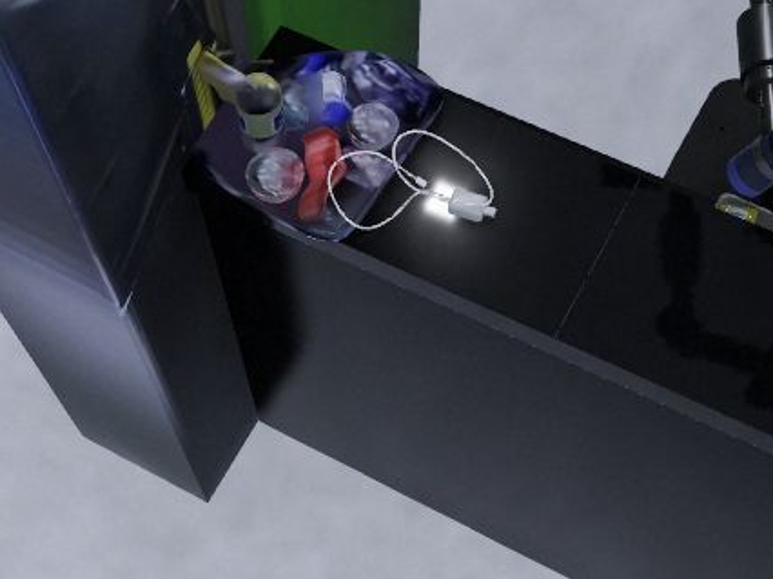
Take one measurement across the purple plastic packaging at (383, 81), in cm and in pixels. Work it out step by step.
Physical span: about 14.1 cm
Endpoints: (352, 63), (427, 106)
Span in the image = sqrt((427 - 352)^2 + (106 - 63)^2) = 86 px
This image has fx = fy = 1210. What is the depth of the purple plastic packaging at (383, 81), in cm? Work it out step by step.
Distance = focal length * physical span / span in the image = 1210 * 14.1 / 86 = 198.4 cm
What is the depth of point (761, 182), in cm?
157.4
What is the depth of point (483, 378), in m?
2.076
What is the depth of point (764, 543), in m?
2.061
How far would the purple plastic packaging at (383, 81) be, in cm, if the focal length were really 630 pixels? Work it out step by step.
Distance = focal length * physical span / span in the image = 630 * 14.1 / 86 = 103.3 cm
